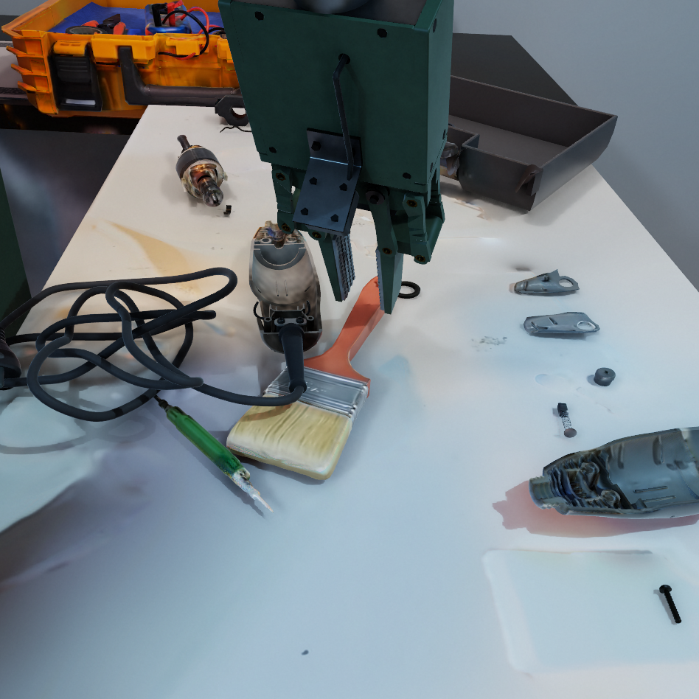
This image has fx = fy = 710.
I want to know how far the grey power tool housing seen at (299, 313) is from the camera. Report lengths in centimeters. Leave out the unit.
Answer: 47.7
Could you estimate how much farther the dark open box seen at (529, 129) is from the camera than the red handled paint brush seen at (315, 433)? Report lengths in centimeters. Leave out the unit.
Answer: 42.8
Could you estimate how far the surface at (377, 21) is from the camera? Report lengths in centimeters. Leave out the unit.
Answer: 27.6
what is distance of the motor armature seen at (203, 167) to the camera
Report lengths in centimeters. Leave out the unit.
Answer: 63.0
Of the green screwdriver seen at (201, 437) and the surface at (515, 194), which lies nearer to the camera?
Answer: green screwdriver seen at (201, 437)
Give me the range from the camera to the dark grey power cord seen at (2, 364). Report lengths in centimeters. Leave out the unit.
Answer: 41.6
